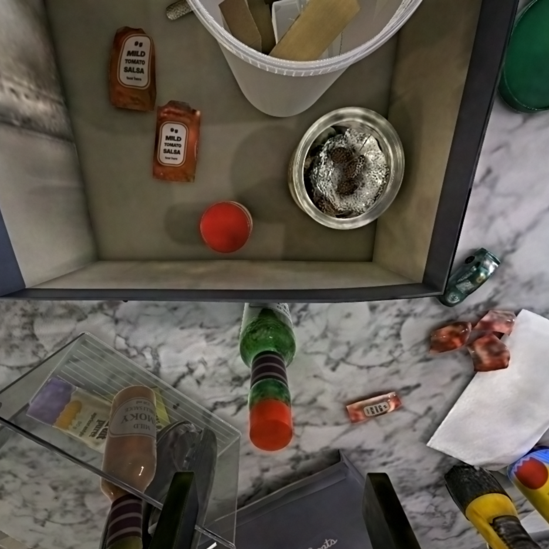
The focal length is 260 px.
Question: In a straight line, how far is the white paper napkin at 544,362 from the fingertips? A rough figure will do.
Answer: Estimated at 42 cm.

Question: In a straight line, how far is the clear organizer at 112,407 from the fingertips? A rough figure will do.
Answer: Estimated at 23 cm.

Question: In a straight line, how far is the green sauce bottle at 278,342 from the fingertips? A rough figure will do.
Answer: Estimated at 10 cm.

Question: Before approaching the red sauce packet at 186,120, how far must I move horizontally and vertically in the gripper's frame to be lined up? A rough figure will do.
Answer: The sideways and vertical offset from the gripper's axis to the red sauce packet at 186,120 is 8 cm to the left and 17 cm up.

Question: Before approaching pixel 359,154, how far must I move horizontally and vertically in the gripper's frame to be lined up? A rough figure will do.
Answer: Aligning the claw with pixel 359,154 in the gripper's own frame takes 8 cm to the right and 14 cm up.

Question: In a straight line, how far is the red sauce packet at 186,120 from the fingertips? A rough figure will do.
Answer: Estimated at 28 cm.

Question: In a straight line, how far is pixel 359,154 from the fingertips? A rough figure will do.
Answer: Estimated at 23 cm.

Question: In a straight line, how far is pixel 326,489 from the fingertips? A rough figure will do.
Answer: Estimated at 35 cm.

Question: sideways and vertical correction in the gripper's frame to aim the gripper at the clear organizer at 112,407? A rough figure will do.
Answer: It's 16 cm to the left and 10 cm down in the gripper's frame.

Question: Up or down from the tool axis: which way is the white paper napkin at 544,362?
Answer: In gripper coordinates, pointing straight at the white paper napkin at 544,362 requires the gripper to move down.

